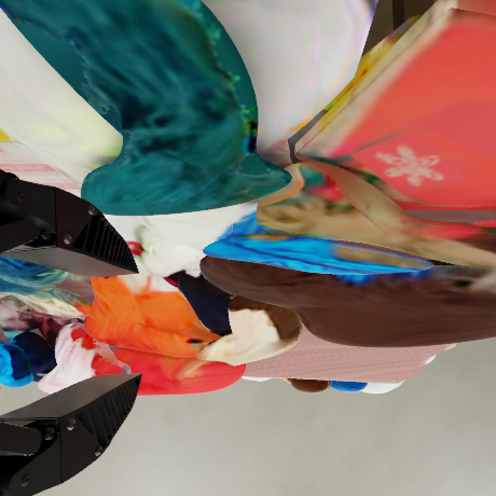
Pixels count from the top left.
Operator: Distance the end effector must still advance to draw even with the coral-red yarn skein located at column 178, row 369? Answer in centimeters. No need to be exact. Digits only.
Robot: 36
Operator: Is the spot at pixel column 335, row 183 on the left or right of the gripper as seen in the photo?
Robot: right
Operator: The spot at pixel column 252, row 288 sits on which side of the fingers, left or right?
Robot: right
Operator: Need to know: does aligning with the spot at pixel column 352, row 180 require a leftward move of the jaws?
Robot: no
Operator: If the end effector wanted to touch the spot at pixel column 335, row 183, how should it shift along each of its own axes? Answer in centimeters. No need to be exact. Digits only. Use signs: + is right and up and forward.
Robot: [13, 11, 10]
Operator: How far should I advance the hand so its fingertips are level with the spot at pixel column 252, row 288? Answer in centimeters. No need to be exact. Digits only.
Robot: 27
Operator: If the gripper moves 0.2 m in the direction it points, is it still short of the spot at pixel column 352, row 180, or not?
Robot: no
